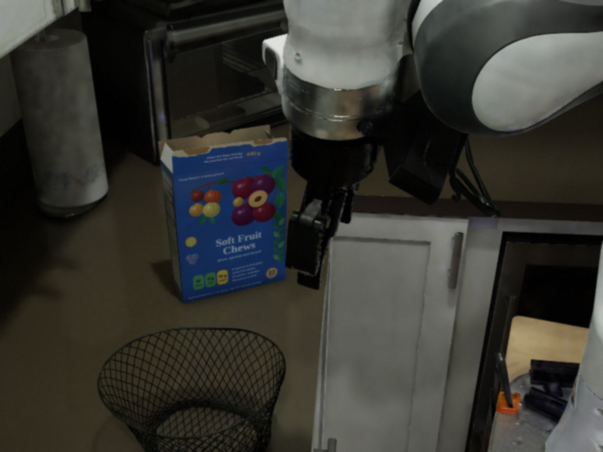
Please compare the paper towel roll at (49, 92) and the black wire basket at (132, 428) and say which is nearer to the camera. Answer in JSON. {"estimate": "black wire basket"}
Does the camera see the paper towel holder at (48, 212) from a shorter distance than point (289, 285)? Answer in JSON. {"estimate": false}
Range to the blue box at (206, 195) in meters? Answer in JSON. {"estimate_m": 1.02}
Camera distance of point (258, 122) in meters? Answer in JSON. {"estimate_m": 1.65}
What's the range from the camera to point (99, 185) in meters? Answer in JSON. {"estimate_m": 1.34}
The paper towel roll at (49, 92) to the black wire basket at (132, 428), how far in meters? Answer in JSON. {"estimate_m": 0.67}
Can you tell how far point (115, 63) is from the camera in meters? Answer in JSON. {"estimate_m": 1.48}
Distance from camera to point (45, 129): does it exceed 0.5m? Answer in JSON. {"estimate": true}
